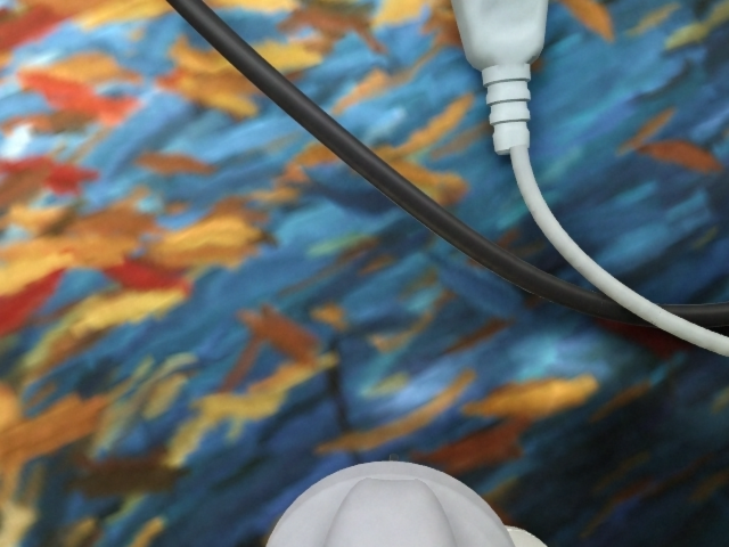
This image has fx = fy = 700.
The z-distance from the camera to the black power cable at (x=242, y=57) is 143 mm.
The z-distance from the camera to the spot at pixel (x=690, y=472) is 167 mm.
The z-distance from the camera to the spot at pixel (x=519, y=530) is 157 mm.
The z-distance from the camera to the spot at pixel (x=129, y=86) is 159 mm.
The z-distance from the camera to the spot at pixel (x=29, y=169) is 156 mm.
The z-distance from the camera to the spot at pixel (x=562, y=162) is 168 mm.
The spot at pixel (x=65, y=235) is at a depth of 156 mm.
In the real scene, the spot at pixel (x=29, y=169) and the black power cable at (x=242, y=57) are separated by 55 mm, point to point.
